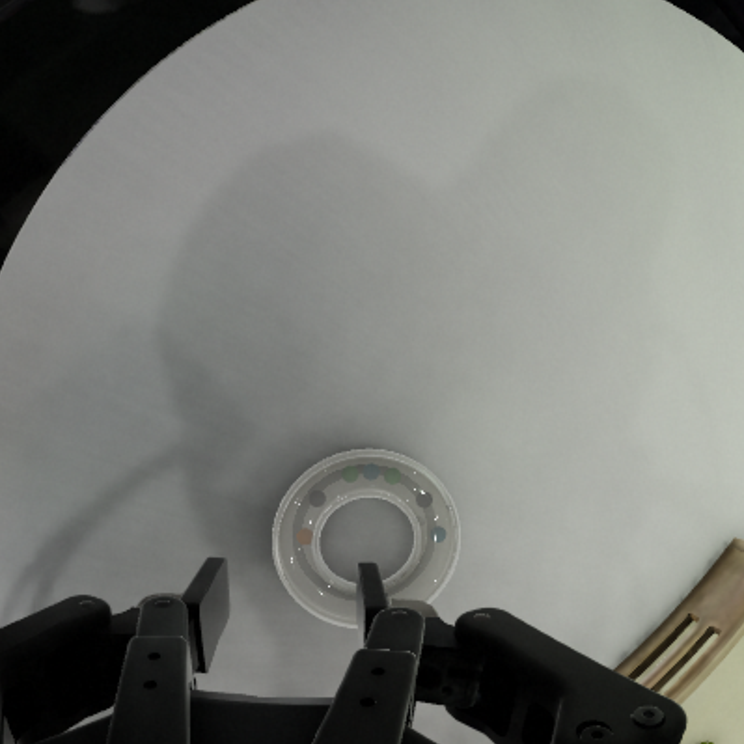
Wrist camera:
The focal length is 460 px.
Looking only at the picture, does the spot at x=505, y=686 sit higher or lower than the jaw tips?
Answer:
In the picture, the spot at x=505, y=686 appears lower than the jaw tips.
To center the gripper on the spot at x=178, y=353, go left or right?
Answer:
Left, I think.
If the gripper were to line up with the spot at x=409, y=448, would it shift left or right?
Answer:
The answer is right.
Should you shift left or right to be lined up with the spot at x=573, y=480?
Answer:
Easy: right.
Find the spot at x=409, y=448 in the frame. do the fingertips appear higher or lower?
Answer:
In the frame, the fingertips appear lower than the spot at x=409, y=448.
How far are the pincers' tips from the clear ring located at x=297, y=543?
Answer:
The clear ring located at x=297, y=543 is 43mm away.
